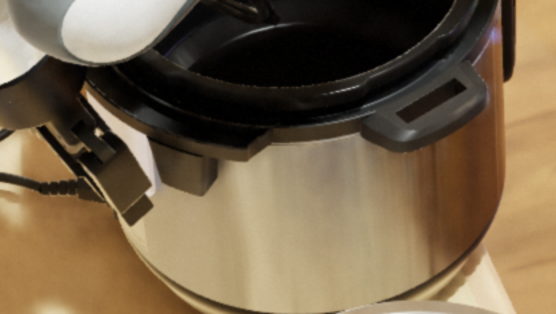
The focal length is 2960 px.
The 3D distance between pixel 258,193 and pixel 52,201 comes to 0.28 metres.
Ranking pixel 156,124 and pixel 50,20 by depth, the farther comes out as pixel 156,124.
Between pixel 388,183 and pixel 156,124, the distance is 0.15 metres.
